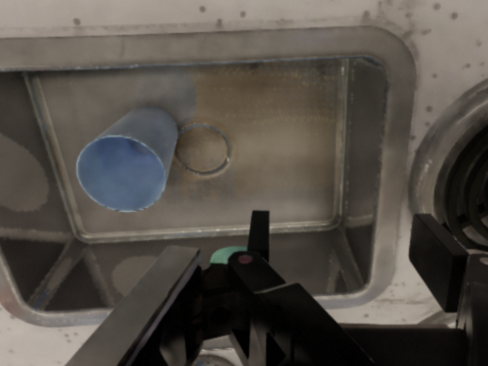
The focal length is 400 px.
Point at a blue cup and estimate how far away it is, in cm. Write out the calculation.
Pixel: (135, 145)
Edge pixels: (90, 196), (177, 130)
Span in pixels = sqrt((177 - 90)^2 + (196 - 130)^2) = 109 px
Actual span ≈ 7.1 cm
Depth = focal length * actual span / span in pixels = 400 * 7.1 / 109 = 26.1 cm
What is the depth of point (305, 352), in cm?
7.7
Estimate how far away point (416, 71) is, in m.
0.204
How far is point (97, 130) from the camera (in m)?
0.279
